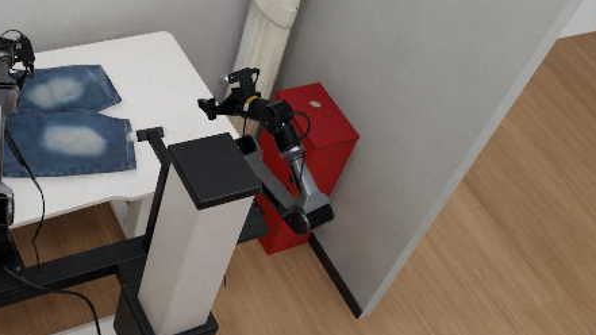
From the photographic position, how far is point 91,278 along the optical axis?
1.856 meters

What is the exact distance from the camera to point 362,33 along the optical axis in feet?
8.439

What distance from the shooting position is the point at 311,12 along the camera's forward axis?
9.155 feet

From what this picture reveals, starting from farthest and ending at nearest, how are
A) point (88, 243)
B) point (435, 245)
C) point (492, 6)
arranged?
1. point (435, 245)
2. point (88, 243)
3. point (492, 6)

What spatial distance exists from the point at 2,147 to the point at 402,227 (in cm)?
136.5

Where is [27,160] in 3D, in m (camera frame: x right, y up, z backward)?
(-0.718, 0.020, -2.084)

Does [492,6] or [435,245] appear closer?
[492,6]

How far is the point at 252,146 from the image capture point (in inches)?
78.53

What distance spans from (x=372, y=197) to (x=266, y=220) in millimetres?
463

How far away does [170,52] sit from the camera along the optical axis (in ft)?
8.326

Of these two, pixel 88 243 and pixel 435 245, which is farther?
pixel 435 245

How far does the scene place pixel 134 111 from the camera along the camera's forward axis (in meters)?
2.324

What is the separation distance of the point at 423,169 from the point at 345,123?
0.364 meters

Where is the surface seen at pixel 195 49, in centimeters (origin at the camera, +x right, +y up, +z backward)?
(-37.9, 43.7, -290.8)

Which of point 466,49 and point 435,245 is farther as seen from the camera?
point 435,245

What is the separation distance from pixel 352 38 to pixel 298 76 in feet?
1.256

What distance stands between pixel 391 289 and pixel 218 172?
1.838 meters

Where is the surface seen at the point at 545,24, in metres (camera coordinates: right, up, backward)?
(0.611, 0.352, -1.962)

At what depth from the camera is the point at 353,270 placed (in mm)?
2924

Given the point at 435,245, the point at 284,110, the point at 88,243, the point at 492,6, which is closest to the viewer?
the point at 284,110

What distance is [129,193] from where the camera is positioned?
6.962ft

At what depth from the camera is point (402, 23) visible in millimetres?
2403

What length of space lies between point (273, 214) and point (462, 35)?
1055 mm
